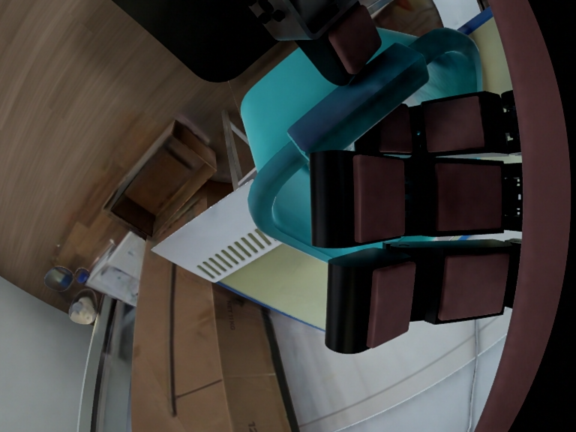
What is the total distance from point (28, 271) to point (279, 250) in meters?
1.681

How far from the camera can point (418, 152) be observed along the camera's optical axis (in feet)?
0.428

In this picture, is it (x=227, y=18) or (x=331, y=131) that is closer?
(x=331, y=131)

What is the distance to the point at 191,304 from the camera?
2.324 feet

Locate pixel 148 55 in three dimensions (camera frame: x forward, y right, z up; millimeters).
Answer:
(782, -483, 553)

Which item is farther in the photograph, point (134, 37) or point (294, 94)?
point (134, 37)

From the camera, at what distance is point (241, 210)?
14.51 inches

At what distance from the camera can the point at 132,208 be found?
1.059 metres

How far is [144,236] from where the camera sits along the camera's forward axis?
1202 millimetres

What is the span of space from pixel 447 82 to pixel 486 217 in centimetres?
9.8

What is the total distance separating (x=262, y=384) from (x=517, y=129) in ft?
2.029

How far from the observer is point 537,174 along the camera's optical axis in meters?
0.012

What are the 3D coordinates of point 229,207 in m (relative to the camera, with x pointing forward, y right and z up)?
(0.362, -0.076, 0.011)

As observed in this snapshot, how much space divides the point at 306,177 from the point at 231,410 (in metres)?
0.483

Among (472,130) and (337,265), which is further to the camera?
(472,130)

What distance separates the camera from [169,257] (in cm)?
38.6

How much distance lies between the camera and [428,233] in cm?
9.2
